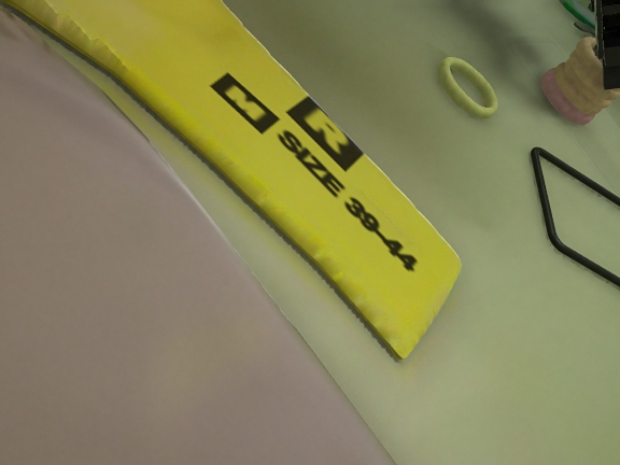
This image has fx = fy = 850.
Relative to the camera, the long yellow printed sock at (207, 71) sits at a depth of 321mm.
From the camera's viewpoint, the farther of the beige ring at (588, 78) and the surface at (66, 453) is the beige ring at (588, 78).
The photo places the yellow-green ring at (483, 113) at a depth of 450mm.
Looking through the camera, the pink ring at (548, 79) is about 528mm away.
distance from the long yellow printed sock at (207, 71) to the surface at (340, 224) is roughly 76mm
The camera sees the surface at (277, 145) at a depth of 321mm.
